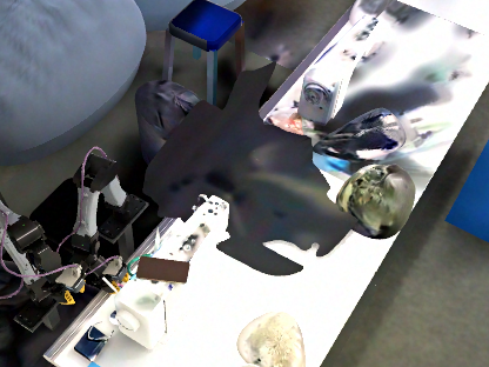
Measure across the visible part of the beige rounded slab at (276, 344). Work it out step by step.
Physical size ≈ 22.3 cm
Edges: (248, 324), (305, 364)
Apparent size = √((305 − 248)² + (364 − 324)²) = 70 px
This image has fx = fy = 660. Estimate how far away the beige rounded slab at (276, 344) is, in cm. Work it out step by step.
Distance from the camera = focal length × physical size ÷ apparent size = 660 × 22.3 ÷ 70 = 210.3 cm
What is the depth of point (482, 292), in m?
3.17
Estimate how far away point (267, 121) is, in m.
2.73
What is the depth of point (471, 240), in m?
3.35
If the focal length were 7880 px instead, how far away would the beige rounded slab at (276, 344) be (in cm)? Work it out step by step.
Distance from the camera = focal length × physical size ÷ apparent size = 7880 × 22.3 ÷ 70 = 2510.3 cm
